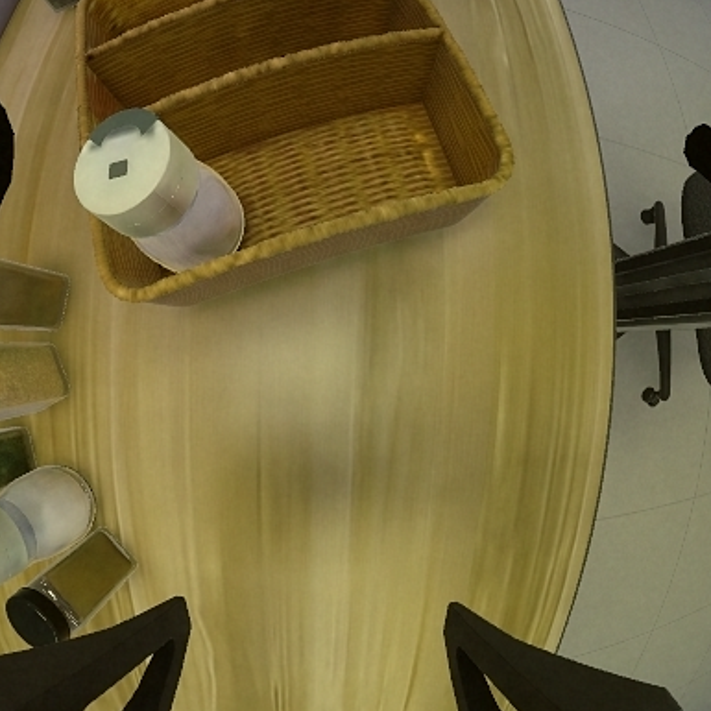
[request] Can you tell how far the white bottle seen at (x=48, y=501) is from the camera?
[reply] 7.7 in
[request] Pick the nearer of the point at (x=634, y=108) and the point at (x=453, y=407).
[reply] the point at (x=453, y=407)
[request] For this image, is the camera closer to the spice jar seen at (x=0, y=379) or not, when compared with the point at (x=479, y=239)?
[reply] yes
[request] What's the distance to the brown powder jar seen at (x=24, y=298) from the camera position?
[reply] 7.7 in
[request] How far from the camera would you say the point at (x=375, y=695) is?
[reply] 10.4 in
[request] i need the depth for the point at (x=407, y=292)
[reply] 10.0 in
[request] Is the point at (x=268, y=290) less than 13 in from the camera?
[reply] yes
